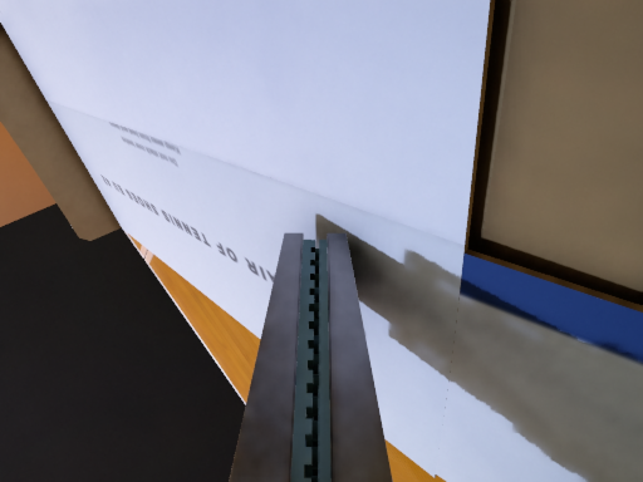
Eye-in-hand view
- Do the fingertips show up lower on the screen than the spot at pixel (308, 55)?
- Yes.
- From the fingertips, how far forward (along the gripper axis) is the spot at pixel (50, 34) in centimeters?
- 12.9 centimeters.
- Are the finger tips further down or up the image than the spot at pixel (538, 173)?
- Down.
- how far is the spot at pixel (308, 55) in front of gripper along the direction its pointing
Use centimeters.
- 1.1 centimeters.
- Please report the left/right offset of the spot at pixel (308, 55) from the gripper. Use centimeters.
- 0.1 centimeters to the left.
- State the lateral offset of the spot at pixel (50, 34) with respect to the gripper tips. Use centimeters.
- 12.7 centimeters to the left.
